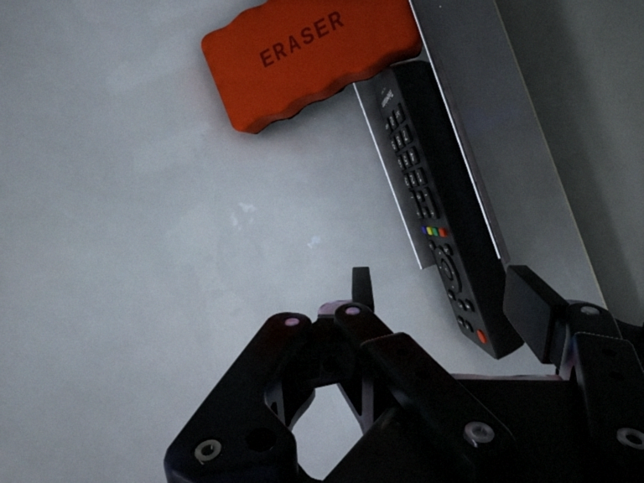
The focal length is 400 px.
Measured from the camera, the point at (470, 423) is 0.071 m away.
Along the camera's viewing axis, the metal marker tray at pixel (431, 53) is 0.185 m out.
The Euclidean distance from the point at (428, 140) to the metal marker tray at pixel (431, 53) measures 0.039 m.
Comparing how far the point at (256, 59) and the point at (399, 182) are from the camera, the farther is the point at (399, 182).
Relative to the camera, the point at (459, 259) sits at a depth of 0.201 m.
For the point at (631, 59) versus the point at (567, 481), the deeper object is the point at (631, 59).
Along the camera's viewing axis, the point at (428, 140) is 0.194 m out.
